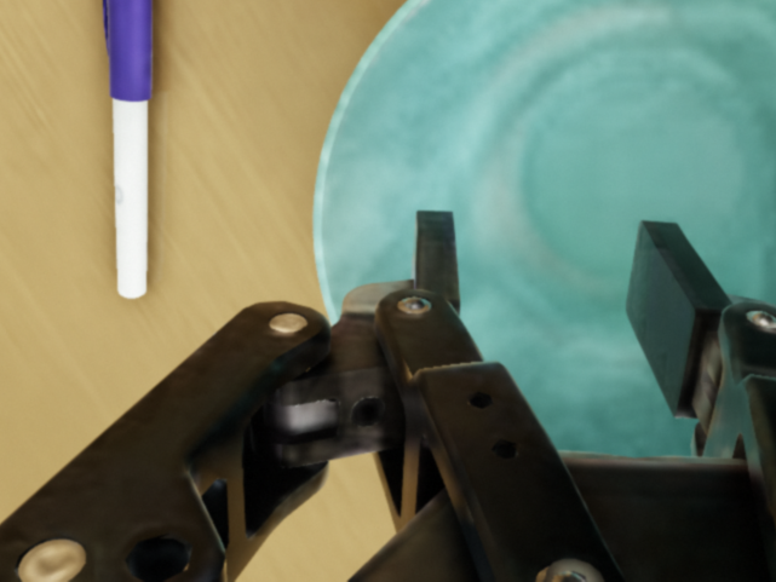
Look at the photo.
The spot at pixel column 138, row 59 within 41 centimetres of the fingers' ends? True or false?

True.

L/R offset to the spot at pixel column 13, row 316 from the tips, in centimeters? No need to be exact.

left by 19

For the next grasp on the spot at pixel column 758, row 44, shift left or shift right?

right

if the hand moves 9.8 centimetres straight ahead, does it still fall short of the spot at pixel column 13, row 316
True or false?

True.

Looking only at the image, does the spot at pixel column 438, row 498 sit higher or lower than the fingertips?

Lower.

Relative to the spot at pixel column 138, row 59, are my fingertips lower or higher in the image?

Lower.

